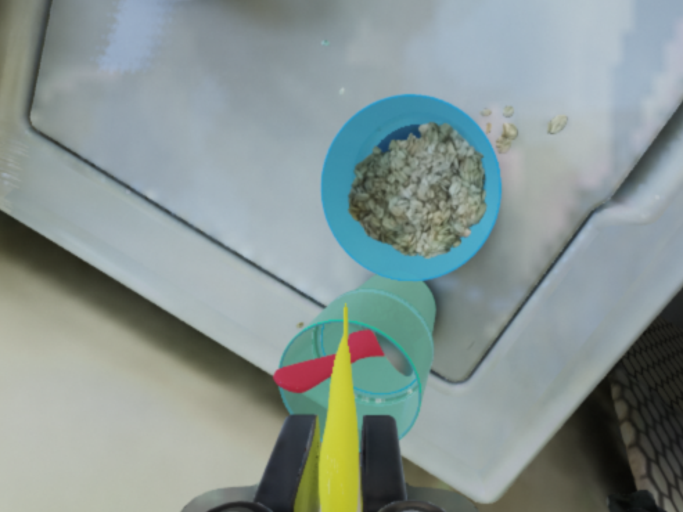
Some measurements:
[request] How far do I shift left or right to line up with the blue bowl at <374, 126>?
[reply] Right 0.010 m
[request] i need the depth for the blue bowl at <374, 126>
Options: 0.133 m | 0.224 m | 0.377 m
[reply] 0.377 m
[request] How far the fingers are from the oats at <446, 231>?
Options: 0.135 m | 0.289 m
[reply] 0.289 m
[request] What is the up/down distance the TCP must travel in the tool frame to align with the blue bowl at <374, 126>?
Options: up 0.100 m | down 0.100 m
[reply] up 0.100 m
